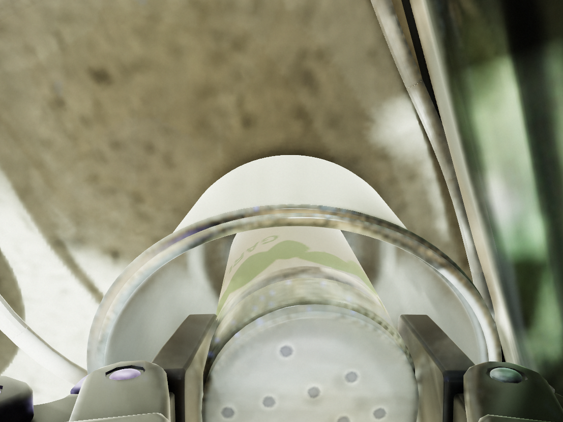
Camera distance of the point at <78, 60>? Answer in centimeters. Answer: Its depth is about 16.6 centimeters.
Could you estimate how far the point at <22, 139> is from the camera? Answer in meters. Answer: The depth is 0.179 meters.
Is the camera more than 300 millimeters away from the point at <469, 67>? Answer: No
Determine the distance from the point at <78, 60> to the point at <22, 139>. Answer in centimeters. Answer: I get 3.8 centimeters.
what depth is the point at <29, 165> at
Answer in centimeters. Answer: Roughly 18.3 centimeters from the viewpoint.
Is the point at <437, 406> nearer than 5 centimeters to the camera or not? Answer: No
